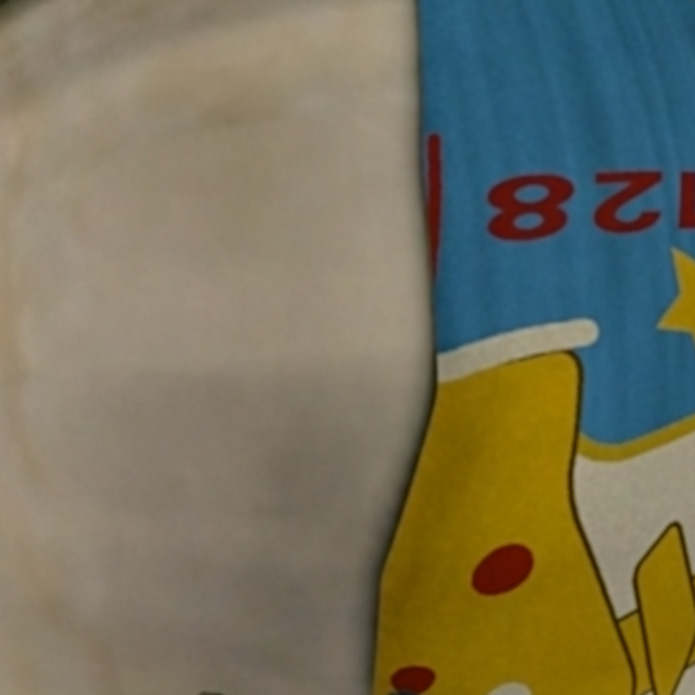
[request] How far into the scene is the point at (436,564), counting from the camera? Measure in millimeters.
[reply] 101
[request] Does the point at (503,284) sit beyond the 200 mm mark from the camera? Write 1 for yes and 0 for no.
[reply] 0
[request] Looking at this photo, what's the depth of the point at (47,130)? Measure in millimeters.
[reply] 109
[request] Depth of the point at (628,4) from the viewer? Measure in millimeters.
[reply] 87
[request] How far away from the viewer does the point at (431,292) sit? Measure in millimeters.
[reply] 105
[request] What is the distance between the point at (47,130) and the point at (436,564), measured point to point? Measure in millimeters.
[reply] 153
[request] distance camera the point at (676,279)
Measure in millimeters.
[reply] 94
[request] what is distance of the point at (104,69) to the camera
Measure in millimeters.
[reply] 105
